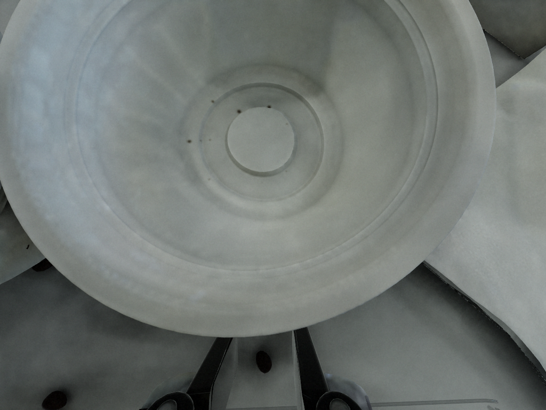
Q1. Work out how far the point at 2,5 is from the camera's viewpoint. Report lengths in inches.
A1. 4.8 inches

Q2. In this picture, how far from the camera is the coffee bean at 264,364? Report lengths in inches.
A2. 3.3 inches

Q3. please estimate depth for the point at 259,94
Report lengths in inches.
A3. 4.3 inches

Q4. Estimate the camera's range to the point at 106,393. Report lengths in inches.
A4. 3.4 inches

Q5. Which sits closer to the camera, the point at 356,30 or the point at 318,111, in this frame?
A5. the point at 356,30

Q6. distance from camera to the point at 263,30? Report lengths in inches.
A6. 3.7 inches

Q7. Range to the point at 66,358? Report lengths in inches.
A7. 3.5 inches

